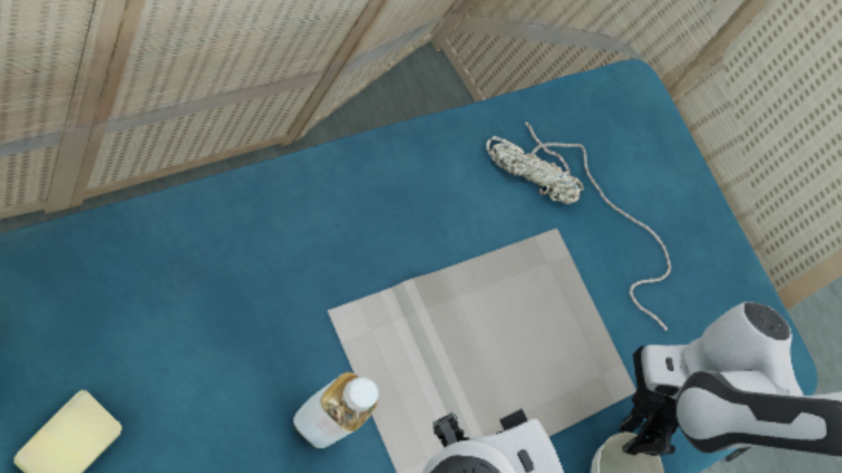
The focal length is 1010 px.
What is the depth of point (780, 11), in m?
1.79
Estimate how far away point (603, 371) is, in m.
1.63
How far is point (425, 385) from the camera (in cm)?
148.2
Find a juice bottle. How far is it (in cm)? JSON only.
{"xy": [317, 424], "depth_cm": 131.0}
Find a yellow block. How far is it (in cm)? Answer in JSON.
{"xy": [53, 445], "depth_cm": 120.2}
